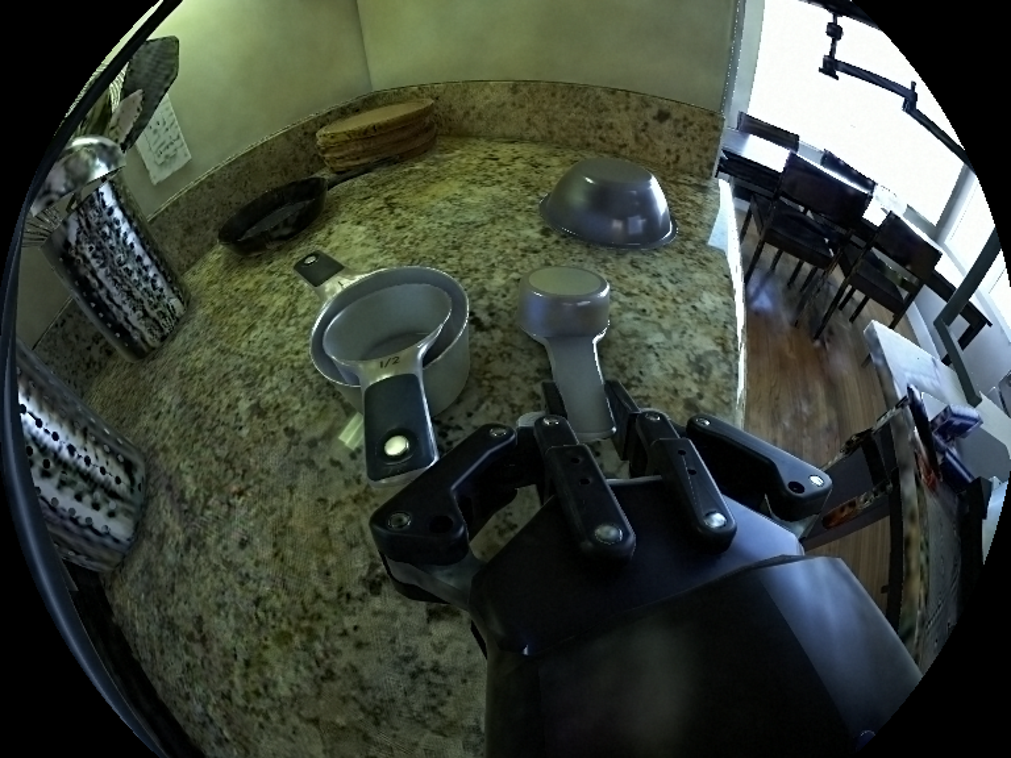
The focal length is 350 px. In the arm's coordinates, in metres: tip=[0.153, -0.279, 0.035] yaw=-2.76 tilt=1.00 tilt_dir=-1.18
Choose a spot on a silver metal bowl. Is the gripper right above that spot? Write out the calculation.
Silver metal bowl: at (603, 192)
Spot straight below the gripper: (573, 422)
Offset right in the image ≈ 0.049 m
Offset up in the image ≈ 0.188 m
Image right, in the arm's axes = (cos(yaw), sin(yaw)) = (cos(-2.76), sin(-2.76)) = (-0.928, -0.372)
Image up, in the arm's axes = (-sin(yaw), cos(yaw)) = (0.372, -0.928)
Move = offset right × image right + offset up × image up = 0.049 × (-0.928, -0.372) + 0.188 × (0.372, -0.928) = (0.024, -0.193) m
New position = tip + move = (0.153, -0.279) + (0.024, -0.193) = (0.177, -0.472) m
Length of the move = √(0.024² + (-0.193)²) = 0.194 m
Lined up (within 0.02 m)? 0.194 ≥ 0.02, so no
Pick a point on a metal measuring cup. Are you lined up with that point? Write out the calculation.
Metal measuring cup: at (390, 350)
Spot straight below the gripper: (573, 422)
Offset right in the image ≈ -0.107 m
Offset up in the image ≈ 0.050 m
Image right, in the arm's axes = (cos(yaw), sin(yaw)) = (cos(-2.76), sin(-2.76)) = (-0.928, -0.372)
Image up, in the arm's axes = (-sin(yaw), cos(yaw)) = (0.372, -0.928)
Move = offset right × image right + offset up × image up = -0.107 × (-0.928, -0.372) + 0.050 × (0.372, -0.928) = (0.118, -0.007) m
New position = tip + move = (0.153, -0.279) + (0.118, -0.007) = (0.271, -0.286) m
Length of the move = √(0.118² + (-0.007)²) = 0.118 m
Lined up (within 0.02 m)? 0.118 ≥ 0.02, so no
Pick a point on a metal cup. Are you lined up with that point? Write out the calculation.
Metal cup: at (345, 286)
Spot straight below the gripper: (573, 422)
Offset right in the image ≈ -0.128 m
Offset up in the image ≈ 0.067 m
Image right, in the arm's axes = (cos(yaw), sin(yaw)) = (cos(-2.76), sin(-2.76)) = (-0.928, -0.372)
Image up, in the arm's axes = (-sin(yaw), cos(yaw)) = (0.372, -0.928)
Move = offset right × image right + offset up × image up = -0.128 × (-0.928, -0.372) + 0.067 × (0.372, -0.928) = (0.144, -0.015) m
New position = tip + move = (0.153, -0.279) + (0.144, -0.015) = (0.297, -0.294) m
Length of the move = √(0.144² + (-0.015)²) = 0.145 m
Lined up (within 0.02 m)? 0.145 ≥ 0.02, so no
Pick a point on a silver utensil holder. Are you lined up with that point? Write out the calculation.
Silver utensil holder: at (112, 302)
Spot straight below the gripper: (573, 422)
Offset right in the image ≈ -0.408 m
Offset up in the image ≈ 0.077 m
Image right, in the arm's axes = (cos(yaw), sin(yaw)) = (cos(-2.76), sin(-2.76)) = (-0.928, -0.372)
Image up, in the arm's axes = (-sin(yaw), cos(yaw)) = (0.372, -0.928)
Move = offset right × image right + offset up × image up = -0.408 × (-0.928, -0.372) + 0.077 × (0.372, -0.928) = (0.407, 0.080) m
New position = tip + move = (0.153, -0.279) + (0.407, 0.080) = (0.560, -0.199) m
Length of the move = √(0.407² + 0.080²) = 0.415 m
Lined up (within 0.02 m)? 0.415 ≥ 0.02, so no
